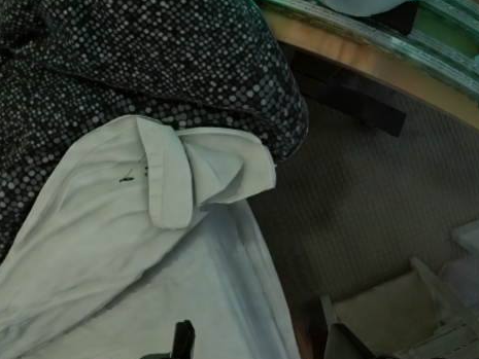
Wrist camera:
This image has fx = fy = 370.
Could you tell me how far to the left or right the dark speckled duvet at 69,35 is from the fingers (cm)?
Close to 16.6 centimeters to the left.
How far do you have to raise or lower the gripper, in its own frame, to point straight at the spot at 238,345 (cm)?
For the arm to point straight at the spot at 238,345, its up/down shift in the tool frame is 18.1 centimeters down.
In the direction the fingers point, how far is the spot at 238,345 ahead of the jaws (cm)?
34.4 centimeters along the approach axis.
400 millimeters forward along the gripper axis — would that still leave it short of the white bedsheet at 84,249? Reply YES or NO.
NO
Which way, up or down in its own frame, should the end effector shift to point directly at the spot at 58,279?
For pointing at the spot at 58,279, the required vertical shift in the gripper's frame is down.
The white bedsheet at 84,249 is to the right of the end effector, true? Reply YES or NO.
NO
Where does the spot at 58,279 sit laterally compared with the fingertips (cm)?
That's 21.5 centimeters to the left.
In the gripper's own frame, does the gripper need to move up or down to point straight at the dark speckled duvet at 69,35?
In the gripper's frame, the vertical direction toward the dark speckled duvet at 69,35 is up.
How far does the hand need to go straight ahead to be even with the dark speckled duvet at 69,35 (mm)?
About 225 millimeters.
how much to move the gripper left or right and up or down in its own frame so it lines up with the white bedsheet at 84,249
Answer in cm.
The gripper should go 17.1 centimeters to the left and 2.5 centimeters down.
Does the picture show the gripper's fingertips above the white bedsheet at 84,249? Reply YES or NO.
NO.
